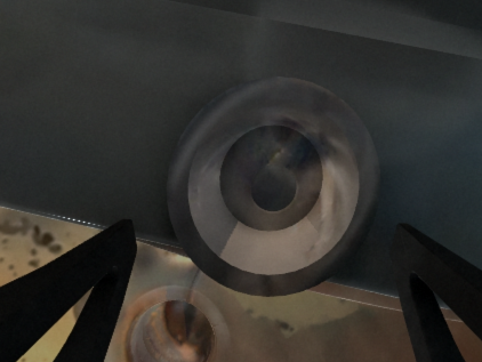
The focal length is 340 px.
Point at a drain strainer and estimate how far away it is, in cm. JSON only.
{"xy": [272, 222], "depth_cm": 12.9}
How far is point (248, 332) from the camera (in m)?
0.295
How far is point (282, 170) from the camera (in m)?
0.101
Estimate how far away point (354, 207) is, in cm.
10.4
